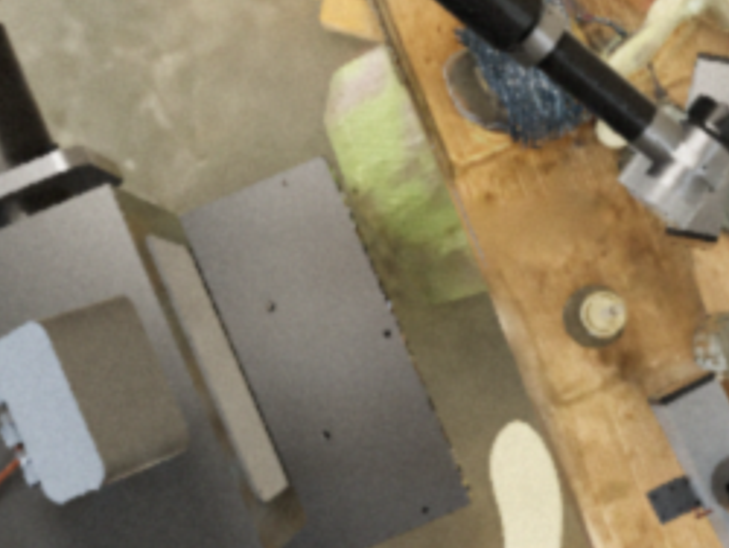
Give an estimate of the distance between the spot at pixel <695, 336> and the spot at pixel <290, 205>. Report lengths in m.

0.81 m

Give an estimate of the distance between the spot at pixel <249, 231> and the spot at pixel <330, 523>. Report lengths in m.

0.40 m

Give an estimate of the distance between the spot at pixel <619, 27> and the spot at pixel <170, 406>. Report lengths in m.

0.70 m

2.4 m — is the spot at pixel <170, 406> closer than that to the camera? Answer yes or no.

yes

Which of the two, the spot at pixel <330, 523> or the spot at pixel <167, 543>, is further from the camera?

the spot at pixel <330, 523>

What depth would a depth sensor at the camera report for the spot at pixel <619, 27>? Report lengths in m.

1.56 m

